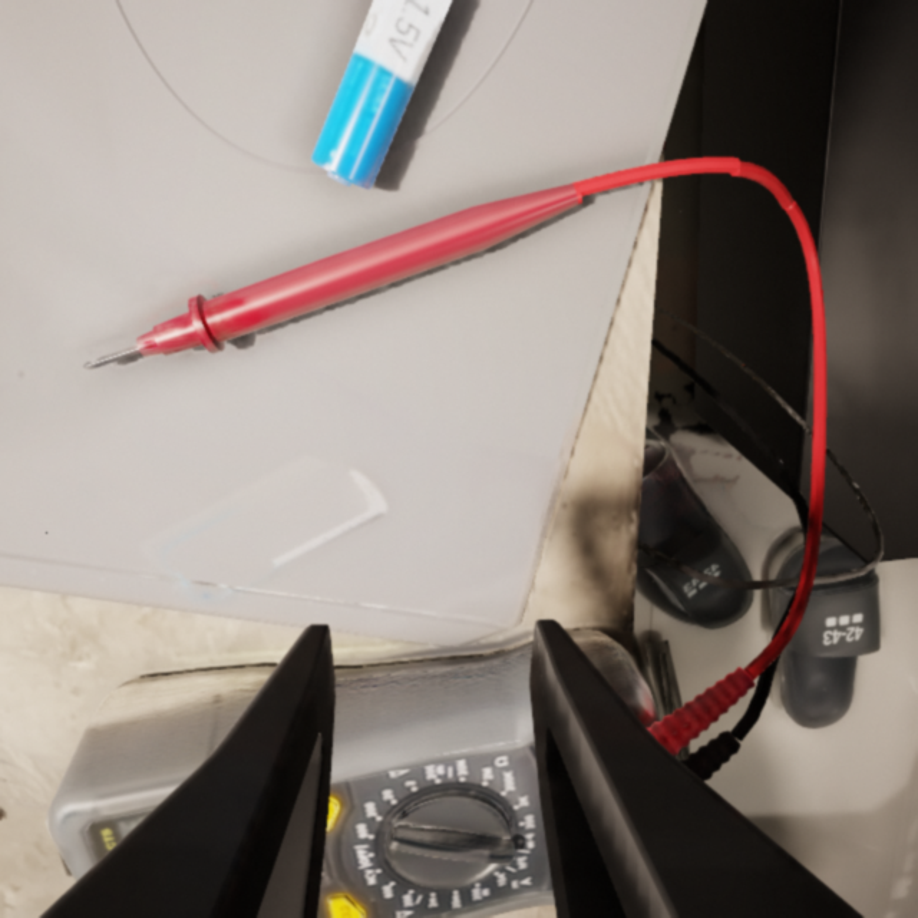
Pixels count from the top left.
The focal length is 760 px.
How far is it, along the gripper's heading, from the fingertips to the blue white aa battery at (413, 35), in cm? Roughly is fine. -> 9 cm
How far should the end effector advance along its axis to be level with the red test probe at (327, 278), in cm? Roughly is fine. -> 8 cm
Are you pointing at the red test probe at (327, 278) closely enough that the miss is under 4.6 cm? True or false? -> True
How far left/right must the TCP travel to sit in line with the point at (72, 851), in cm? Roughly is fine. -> Left 8 cm
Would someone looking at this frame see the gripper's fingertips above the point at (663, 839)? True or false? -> True
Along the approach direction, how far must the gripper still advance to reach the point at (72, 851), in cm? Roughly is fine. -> 2 cm
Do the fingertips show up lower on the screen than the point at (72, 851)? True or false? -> False
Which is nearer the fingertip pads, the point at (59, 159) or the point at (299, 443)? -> The point at (299, 443)
